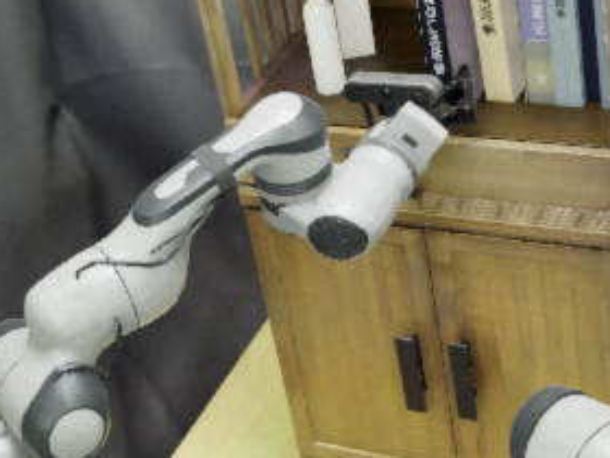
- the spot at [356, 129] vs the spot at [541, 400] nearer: the spot at [541, 400]
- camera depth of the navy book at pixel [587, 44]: 1.96 m
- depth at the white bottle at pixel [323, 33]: 2.09 m
